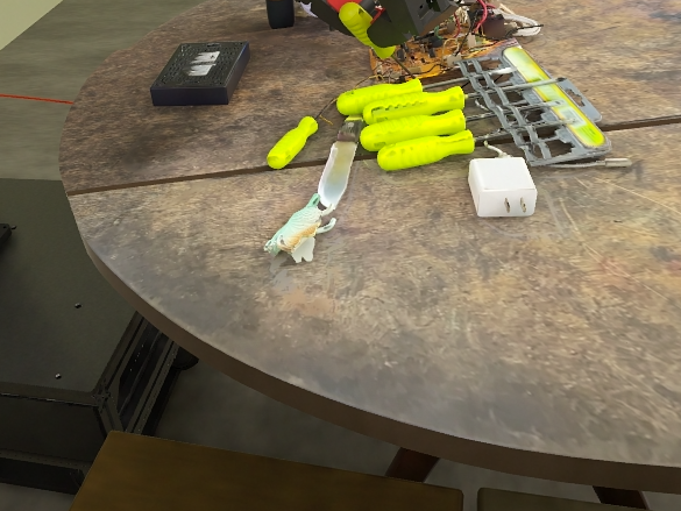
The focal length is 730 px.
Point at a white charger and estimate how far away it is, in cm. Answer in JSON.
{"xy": [502, 178], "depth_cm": 62.3}
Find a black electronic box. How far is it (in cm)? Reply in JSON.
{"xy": [183, 78], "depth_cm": 87.2}
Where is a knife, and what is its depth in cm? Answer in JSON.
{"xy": [335, 181], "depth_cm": 68.2}
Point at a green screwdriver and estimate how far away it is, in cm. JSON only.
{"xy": [350, 9], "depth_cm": 69.8}
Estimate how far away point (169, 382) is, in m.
1.509
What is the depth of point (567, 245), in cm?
58.7
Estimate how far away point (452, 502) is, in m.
0.761
